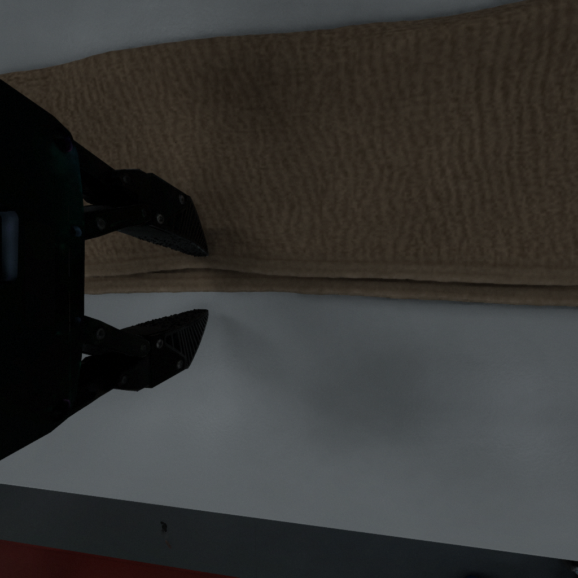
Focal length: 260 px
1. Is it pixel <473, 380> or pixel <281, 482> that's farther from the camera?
pixel <281, 482>
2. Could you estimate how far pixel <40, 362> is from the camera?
about 6.2 centimetres
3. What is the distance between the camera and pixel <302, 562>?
about 131.3 centimetres
